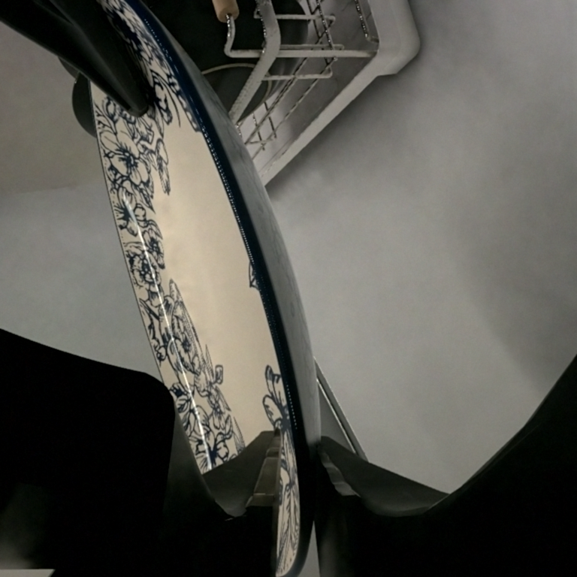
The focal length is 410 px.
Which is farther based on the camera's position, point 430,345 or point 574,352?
point 430,345

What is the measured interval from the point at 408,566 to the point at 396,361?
0.484 m

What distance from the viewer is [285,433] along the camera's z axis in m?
0.135

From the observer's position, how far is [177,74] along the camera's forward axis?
8.0 centimetres

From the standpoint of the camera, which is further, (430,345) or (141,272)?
(430,345)

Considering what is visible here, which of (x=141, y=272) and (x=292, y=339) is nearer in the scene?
(x=292, y=339)

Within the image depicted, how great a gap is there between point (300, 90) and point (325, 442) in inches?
18.70

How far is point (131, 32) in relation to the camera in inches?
5.06

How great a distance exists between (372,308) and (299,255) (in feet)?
0.563

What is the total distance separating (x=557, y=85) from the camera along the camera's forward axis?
279mm

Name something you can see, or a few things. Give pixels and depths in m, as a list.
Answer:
- wire dish rack [224, 10]: 0.262 m

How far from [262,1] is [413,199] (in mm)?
222

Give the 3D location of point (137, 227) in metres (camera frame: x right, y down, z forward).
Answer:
(-0.091, -0.037, 0.248)

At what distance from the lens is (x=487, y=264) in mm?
359

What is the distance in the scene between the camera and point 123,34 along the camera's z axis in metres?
0.136

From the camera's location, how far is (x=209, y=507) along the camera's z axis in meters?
0.024

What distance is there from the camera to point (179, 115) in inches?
5.48

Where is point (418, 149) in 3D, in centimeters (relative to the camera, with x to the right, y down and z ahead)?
(12.5, -13.3, 39.3)
